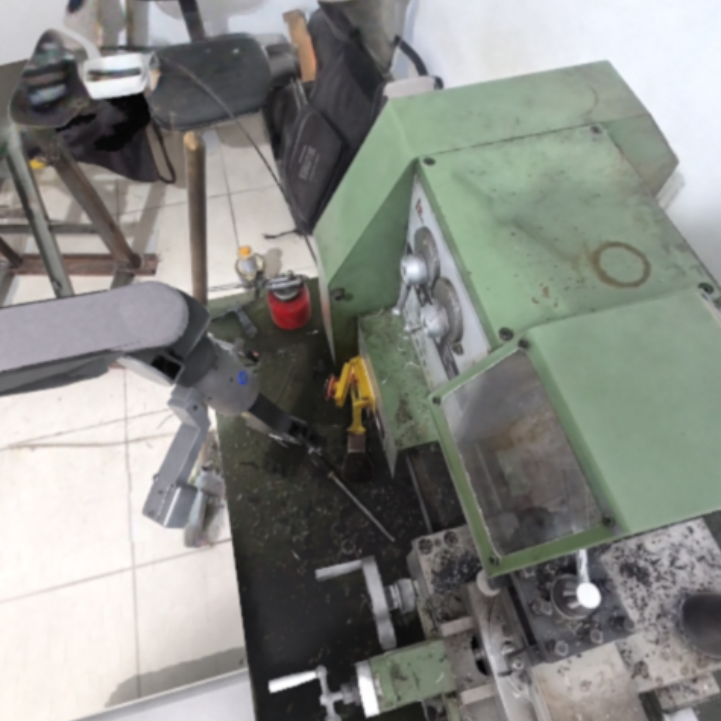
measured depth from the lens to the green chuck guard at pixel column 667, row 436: 294 mm
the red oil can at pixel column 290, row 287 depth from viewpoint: 745 mm
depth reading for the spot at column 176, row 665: 1288 mm
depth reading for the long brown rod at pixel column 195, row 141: 437 mm
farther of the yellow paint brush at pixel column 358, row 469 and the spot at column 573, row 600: the yellow paint brush at pixel column 358, row 469
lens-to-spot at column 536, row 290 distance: 373 mm
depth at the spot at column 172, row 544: 1416 mm
